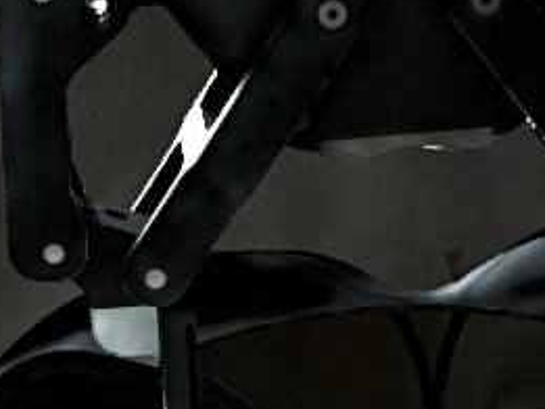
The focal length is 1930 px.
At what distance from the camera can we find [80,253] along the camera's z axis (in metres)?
0.346

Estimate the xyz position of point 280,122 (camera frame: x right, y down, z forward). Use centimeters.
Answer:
(0.1, -1.4, 33.9)

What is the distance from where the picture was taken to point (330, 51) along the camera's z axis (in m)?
0.336

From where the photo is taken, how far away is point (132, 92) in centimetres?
134.5

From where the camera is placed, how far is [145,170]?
54.40 inches

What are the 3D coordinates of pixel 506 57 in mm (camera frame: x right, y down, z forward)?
(40, -25, 339)

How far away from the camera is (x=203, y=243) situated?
0.348m

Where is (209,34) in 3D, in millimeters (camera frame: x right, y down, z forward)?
(-11, -30, 341)

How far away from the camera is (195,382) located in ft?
1.172

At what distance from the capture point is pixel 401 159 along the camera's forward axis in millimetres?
1542

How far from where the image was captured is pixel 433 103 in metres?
0.347

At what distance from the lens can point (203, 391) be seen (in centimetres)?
72.1
